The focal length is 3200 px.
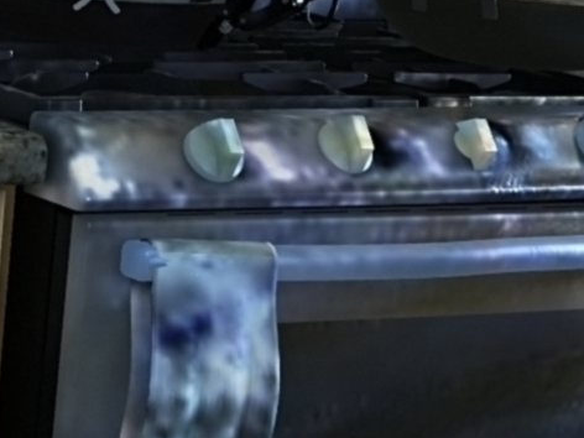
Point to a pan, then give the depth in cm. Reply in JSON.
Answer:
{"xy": [130, 11], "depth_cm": 266.4}

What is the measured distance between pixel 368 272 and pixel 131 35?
351mm

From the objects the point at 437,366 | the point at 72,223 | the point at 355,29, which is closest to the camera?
the point at 72,223

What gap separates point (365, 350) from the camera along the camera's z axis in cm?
254.4

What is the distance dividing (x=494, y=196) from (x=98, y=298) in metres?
0.364

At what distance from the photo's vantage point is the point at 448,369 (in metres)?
2.597

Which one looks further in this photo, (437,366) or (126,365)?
(437,366)

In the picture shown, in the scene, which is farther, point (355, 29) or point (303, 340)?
point (355, 29)

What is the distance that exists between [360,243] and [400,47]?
0.423m

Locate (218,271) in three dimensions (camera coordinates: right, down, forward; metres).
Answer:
(-0.055, 0.039, 2.400)

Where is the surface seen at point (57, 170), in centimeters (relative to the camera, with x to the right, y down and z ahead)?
(-17.6, -3.7, 239.3)

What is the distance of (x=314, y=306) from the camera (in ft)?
8.224

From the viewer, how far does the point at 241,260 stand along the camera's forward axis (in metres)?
2.407

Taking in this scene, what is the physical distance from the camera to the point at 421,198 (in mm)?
2532

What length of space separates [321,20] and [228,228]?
2.287 feet

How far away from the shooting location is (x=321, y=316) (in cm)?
251.2

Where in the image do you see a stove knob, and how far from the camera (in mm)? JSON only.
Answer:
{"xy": [214, 149], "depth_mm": 2431}

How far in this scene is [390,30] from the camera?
308.0cm

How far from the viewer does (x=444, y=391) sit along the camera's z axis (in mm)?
2600
